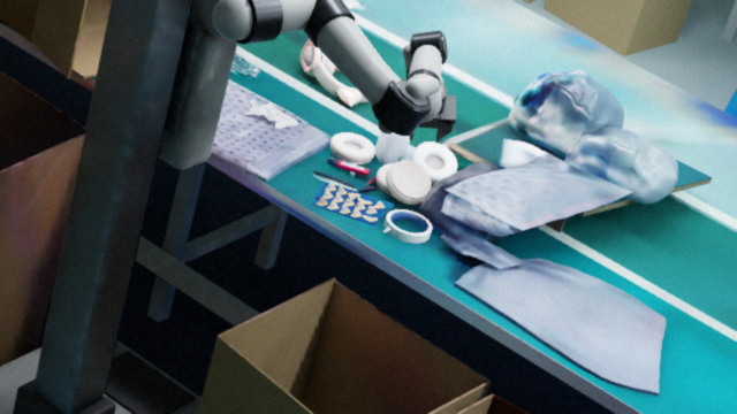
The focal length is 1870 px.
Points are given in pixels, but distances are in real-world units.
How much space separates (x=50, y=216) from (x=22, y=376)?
33.4 centimetres

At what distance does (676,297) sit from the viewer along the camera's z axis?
3693 millimetres

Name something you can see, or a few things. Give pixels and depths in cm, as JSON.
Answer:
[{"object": "crumpled plastic bag", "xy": [544, 107], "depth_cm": 391.5}, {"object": "blue sticker sheet", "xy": [378, 208], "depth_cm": 368.1}]

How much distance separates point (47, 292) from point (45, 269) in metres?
0.079

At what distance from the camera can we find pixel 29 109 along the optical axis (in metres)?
3.954

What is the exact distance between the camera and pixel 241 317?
4270mm

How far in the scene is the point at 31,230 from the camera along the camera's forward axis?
3.844 m

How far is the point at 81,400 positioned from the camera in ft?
11.971

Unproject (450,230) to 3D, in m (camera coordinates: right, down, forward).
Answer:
(0.160, 0.046, 3.641)

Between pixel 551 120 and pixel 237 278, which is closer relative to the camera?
pixel 551 120

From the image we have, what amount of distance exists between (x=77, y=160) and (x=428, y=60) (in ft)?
2.805

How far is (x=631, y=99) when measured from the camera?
443.4cm

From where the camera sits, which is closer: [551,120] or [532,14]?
[551,120]

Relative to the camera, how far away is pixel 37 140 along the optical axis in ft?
13.002

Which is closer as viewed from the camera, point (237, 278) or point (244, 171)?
point (244, 171)

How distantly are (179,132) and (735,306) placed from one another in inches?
45.68

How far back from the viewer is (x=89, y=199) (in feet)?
11.271

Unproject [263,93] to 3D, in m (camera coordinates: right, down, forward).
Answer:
(-0.224, -0.241, 3.984)
